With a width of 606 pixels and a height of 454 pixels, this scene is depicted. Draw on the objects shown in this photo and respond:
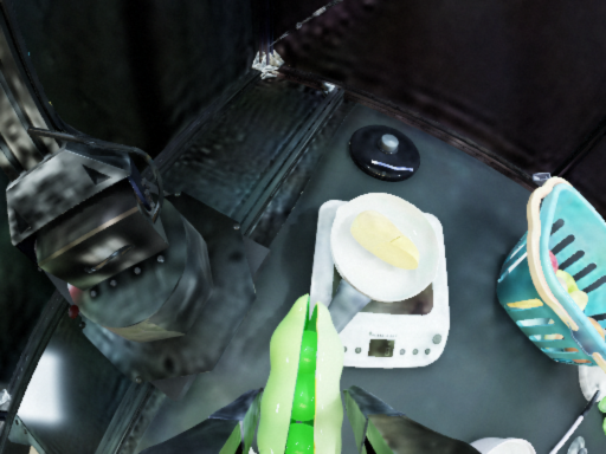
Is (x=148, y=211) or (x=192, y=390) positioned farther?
(x=192, y=390)

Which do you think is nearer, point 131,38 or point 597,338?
point 597,338

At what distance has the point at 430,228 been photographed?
11.26 inches

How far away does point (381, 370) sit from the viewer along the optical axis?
0.892 feet

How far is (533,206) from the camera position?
23.5 centimetres

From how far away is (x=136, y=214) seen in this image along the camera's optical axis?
6.17 inches

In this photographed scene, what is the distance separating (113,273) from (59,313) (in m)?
0.197

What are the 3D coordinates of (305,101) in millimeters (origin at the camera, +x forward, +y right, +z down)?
(464, 5, -221)

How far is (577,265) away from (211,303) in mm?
504

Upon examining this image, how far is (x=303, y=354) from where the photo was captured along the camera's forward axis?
10.6 cm

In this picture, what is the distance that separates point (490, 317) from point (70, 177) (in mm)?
441

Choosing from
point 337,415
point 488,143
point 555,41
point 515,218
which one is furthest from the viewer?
point 488,143

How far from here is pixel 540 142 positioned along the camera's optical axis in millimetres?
350

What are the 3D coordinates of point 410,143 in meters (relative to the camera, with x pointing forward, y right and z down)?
(0.411, 0.168, -0.131)

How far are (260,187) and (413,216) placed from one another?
0.186 m

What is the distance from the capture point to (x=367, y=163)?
38.5cm

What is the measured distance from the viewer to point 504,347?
282 millimetres

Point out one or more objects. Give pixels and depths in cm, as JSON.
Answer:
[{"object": "yellow food", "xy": [368, 228], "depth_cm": 26.6}, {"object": "green vegetable", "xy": [296, 374], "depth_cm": 10.1}, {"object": "black round lid", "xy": [387, 161], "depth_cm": 38.7}, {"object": "teal basket", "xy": [536, 244], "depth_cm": 21.3}]
